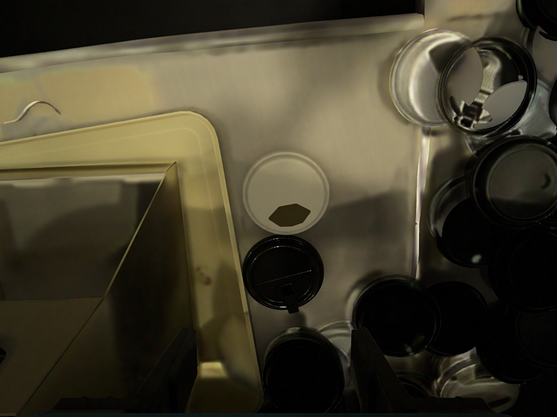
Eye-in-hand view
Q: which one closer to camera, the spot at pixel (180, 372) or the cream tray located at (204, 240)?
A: the spot at pixel (180, 372)
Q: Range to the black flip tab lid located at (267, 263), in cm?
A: ~47.5 cm
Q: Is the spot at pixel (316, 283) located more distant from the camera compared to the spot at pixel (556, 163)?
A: yes
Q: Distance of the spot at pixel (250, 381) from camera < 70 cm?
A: yes
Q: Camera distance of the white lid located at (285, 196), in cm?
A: ~44.8 cm
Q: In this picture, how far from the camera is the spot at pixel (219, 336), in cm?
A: ~49.9 cm
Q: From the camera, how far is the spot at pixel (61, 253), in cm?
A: ~46.5 cm
